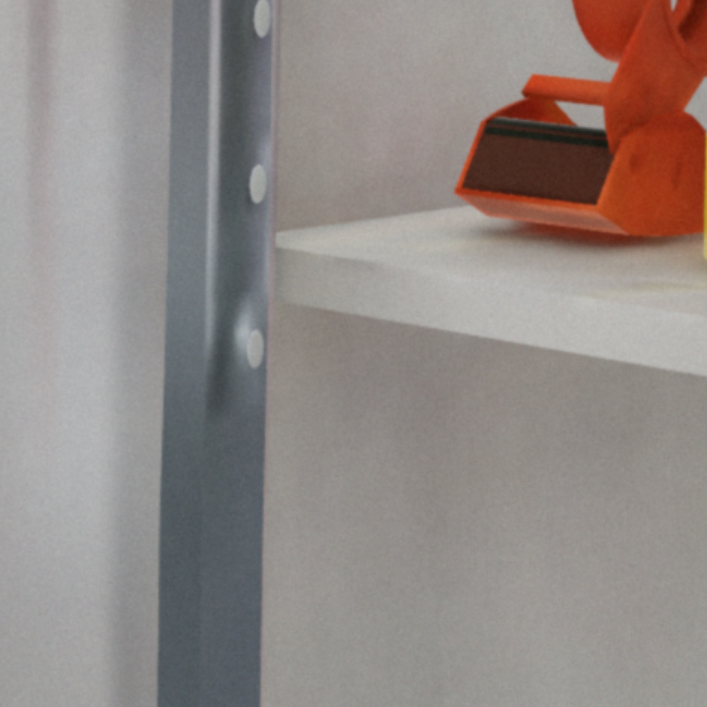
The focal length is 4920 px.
> depth of the point at (352, 173)
Measure in centimetres. Leave out the unit.
190
> So how far away from us is the orange tape dispenser seen at (640, 176) in this picture (centimetres)? Leave out the unit.
181
> Please report the distance between the lens and the point at (409, 550). Measure in centimetres. Leave out the unit.
195
> Distance of the point at (170, 18) from the lens (centimetres)? Leave out the unit.
182
> What's the 3D distance the orange tape dispenser seen at (640, 176) to the point at (352, 173) (centimetres)? Leave out the unit.
14
> More than 400cm between the camera and the point at (63, 316)? (yes/no)
No
> If you stretched a string from the point at (556, 602) straight to the point at (279, 207), how long would it be (centimetres)? Leave out the unit.
24
